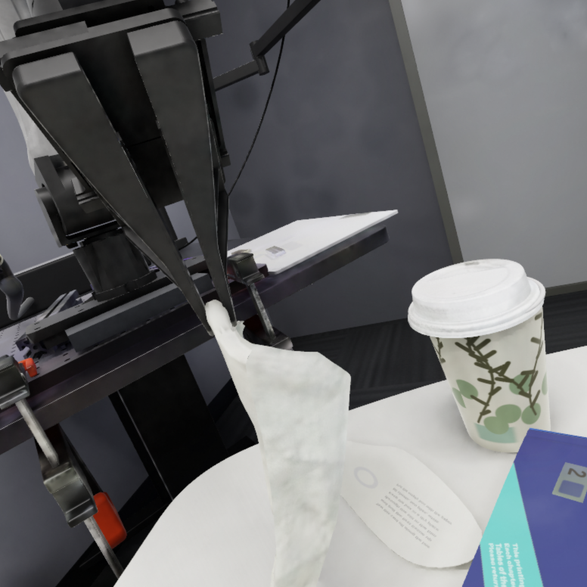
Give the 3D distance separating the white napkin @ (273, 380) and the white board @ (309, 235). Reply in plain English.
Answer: Taking depth into account, the white napkin @ (273, 380) and the white board @ (309, 235) are 0.434 meters apart.
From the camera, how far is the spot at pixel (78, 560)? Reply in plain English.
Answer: The camera's distance to the spot at pixel (78, 560) comes out to 1.289 meters.
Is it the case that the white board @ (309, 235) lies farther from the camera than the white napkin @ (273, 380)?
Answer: yes
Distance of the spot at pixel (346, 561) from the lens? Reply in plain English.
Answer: Relative to the camera, the spot at pixel (346, 561) sits at a depth of 0.270 meters.
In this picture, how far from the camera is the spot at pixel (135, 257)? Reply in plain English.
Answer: The estimated depth of the spot at pixel (135, 257) from the camera is 0.436 meters.
